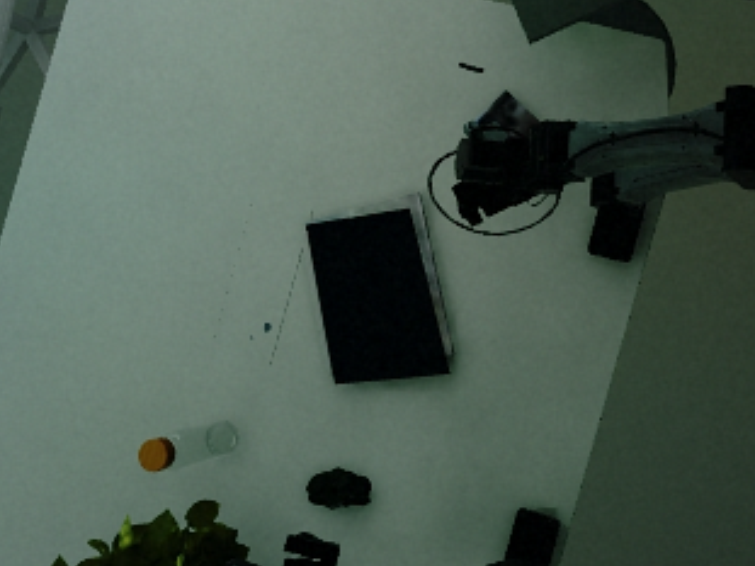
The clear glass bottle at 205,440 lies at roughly 1.20 metres from the camera.
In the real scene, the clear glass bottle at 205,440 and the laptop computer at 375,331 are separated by 0.33 metres, point to point.
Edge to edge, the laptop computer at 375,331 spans 0.22 metres.
